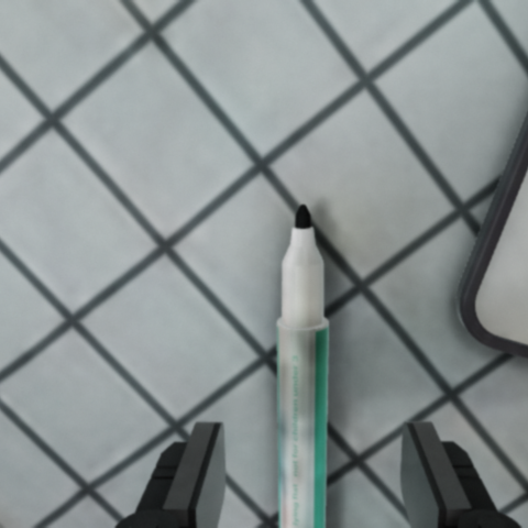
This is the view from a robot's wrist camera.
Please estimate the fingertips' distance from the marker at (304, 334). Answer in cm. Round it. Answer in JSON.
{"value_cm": 3}
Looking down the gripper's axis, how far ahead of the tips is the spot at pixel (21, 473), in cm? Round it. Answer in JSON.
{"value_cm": 4}
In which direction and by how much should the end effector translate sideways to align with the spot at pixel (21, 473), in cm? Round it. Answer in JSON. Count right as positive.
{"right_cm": -10}
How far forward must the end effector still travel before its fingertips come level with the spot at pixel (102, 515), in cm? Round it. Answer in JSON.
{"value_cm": 4}
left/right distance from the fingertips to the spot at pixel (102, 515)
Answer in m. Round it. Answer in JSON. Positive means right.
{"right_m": -0.07}
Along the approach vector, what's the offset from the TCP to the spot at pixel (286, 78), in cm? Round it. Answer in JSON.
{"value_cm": 4}
